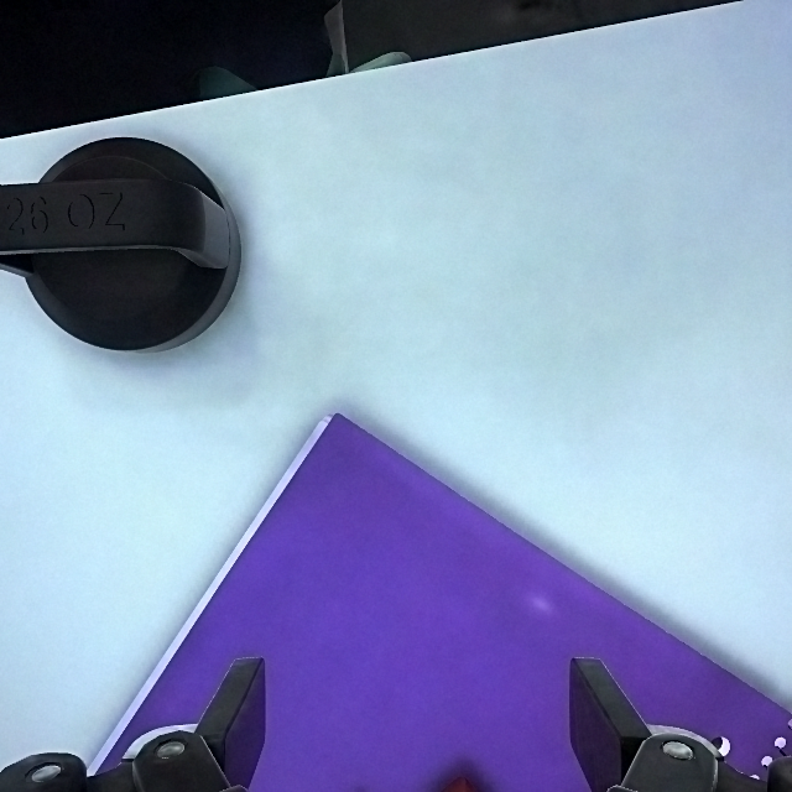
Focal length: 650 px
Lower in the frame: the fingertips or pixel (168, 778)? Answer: pixel (168, 778)
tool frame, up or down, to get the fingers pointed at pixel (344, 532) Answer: up
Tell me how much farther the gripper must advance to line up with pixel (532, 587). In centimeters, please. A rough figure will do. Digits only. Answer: 7
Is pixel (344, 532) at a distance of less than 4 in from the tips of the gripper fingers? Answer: yes
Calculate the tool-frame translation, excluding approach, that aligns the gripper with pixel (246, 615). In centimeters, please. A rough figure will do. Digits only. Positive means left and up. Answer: 6, -1
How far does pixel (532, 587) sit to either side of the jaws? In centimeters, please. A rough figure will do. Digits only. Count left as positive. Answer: -4
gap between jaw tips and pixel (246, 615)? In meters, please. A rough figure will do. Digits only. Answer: 0.09
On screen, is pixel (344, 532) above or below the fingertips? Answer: above
